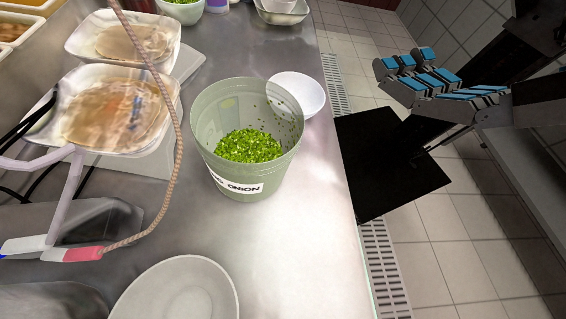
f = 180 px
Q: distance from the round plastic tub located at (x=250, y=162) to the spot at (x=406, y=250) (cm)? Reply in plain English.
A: About 123.8 centimetres.
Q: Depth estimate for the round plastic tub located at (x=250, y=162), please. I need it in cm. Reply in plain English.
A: About 25.7 centimetres from the camera.
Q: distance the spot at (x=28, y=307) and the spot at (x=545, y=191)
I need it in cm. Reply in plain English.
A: Estimated: 198.1 centimetres.
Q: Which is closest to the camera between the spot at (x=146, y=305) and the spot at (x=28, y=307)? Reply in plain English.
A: The spot at (x=28, y=307) is in front.
